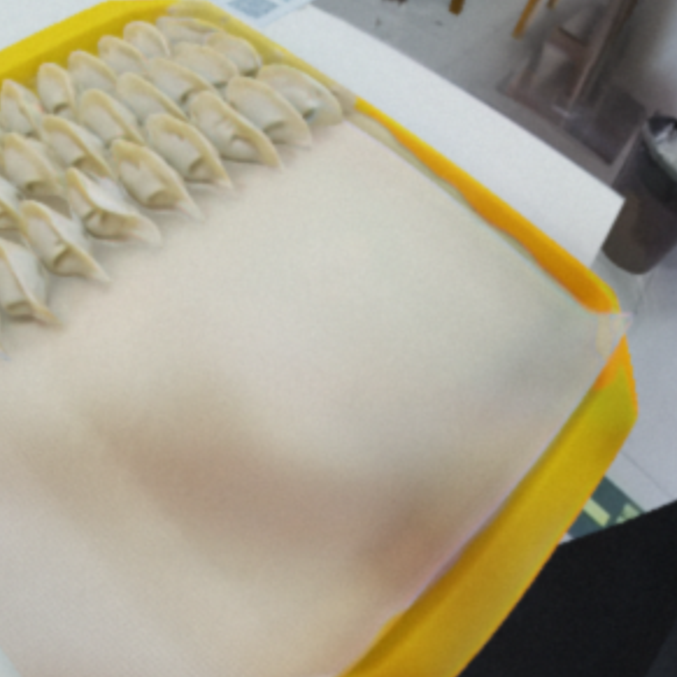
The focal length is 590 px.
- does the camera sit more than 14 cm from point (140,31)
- Yes.
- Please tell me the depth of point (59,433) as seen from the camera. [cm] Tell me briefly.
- Its depth is about 23.1 cm.
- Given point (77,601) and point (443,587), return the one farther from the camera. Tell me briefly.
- Point (443,587) sits farther back.
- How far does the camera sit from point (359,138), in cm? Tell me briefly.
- The depth is 34.0 cm.
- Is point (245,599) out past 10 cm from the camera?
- Yes.
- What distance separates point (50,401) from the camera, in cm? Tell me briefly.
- Close to 24.0 cm.
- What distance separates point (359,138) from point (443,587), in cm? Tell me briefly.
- Approximately 24.8 cm.
